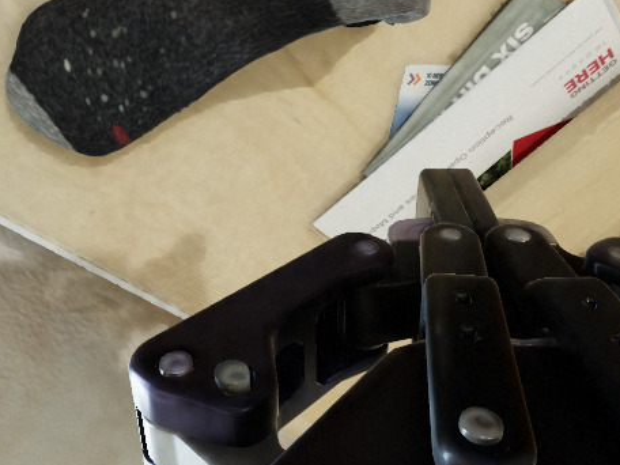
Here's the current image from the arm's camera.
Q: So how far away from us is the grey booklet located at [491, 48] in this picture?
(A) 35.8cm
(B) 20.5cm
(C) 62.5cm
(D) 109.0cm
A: (A) 35.8cm
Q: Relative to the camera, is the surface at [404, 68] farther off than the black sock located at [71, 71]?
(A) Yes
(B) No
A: (A) Yes
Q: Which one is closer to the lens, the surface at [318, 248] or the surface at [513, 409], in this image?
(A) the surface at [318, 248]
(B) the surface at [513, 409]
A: (B) the surface at [513, 409]
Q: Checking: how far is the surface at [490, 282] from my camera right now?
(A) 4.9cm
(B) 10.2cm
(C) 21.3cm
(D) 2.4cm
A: (B) 10.2cm
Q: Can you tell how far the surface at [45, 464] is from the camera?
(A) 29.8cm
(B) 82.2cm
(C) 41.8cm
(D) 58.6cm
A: (C) 41.8cm
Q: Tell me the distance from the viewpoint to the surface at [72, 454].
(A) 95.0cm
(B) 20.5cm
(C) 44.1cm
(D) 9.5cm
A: (C) 44.1cm
